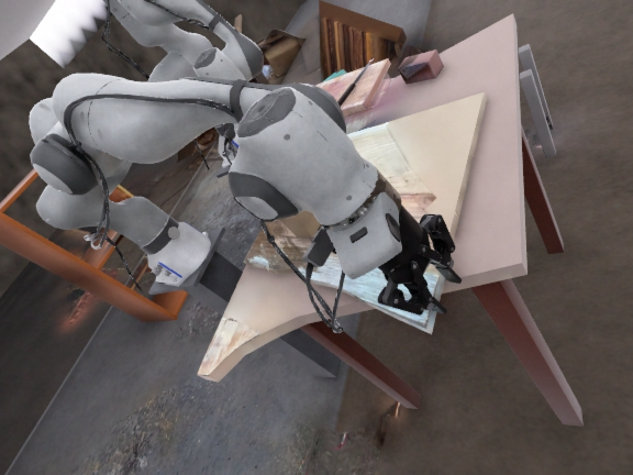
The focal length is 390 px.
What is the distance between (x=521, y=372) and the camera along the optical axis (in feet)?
3.933

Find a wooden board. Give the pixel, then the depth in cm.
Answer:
(361,101), 106.6 cm

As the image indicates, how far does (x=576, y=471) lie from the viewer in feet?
3.228

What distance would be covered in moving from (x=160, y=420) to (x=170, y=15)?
190.6 cm

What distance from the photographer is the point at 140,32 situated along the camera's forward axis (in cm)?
109.2

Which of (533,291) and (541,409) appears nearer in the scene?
(541,409)

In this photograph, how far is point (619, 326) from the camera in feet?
3.653

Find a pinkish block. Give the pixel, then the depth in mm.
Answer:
(423, 70), 938 mm

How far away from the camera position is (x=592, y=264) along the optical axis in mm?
1260

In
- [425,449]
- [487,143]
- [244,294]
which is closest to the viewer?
[487,143]

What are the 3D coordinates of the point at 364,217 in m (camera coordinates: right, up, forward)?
(0.050, 0.021, 0.398)

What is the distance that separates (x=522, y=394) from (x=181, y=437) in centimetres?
152.9

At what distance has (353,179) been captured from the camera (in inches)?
15.19

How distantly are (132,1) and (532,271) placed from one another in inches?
57.04

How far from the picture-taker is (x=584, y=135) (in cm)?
158.9

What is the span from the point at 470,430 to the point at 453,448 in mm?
77

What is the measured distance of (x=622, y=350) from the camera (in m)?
1.075

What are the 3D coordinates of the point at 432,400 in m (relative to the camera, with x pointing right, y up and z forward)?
(0.400, -0.561, 1.314)

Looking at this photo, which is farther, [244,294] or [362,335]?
[362,335]
